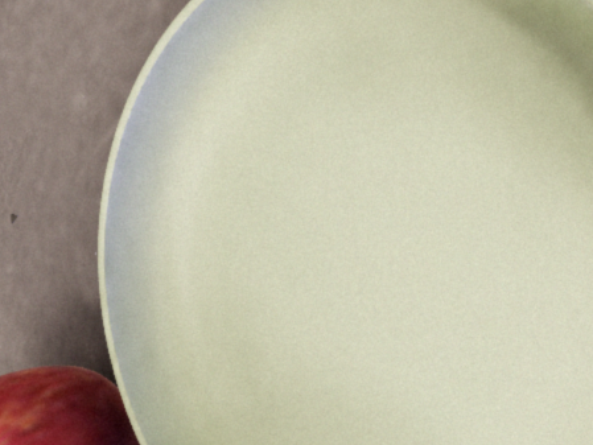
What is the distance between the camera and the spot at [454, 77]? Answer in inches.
8.9 inches
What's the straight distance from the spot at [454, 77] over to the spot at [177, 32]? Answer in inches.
3.2 inches
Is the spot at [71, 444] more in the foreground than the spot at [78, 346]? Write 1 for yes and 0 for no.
1
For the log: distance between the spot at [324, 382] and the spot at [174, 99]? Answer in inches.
3.8 inches
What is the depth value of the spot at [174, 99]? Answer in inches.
10.7 inches
